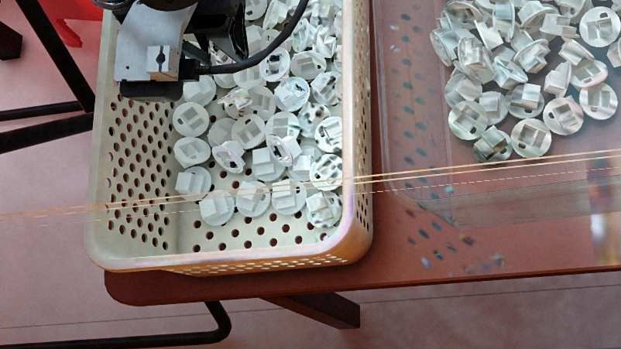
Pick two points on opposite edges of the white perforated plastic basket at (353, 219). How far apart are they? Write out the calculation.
Real size: about 22.5 cm
Edge pixels: (86, 251), (372, 222)
Apparent size = sqrt((372 - 86)^2 + (251 - 222)^2) = 287 px
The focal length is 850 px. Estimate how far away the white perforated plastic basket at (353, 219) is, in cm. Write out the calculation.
Depth = focal length * real size / apparent size = 850 * 22.5 / 287 = 66.6 cm
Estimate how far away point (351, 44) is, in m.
0.663
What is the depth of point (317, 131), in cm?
75.5
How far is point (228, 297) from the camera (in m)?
0.752
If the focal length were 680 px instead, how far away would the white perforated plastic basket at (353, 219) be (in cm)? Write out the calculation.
Depth = focal length * real size / apparent size = 680 * 22.5 / 287 = 53.3 cm
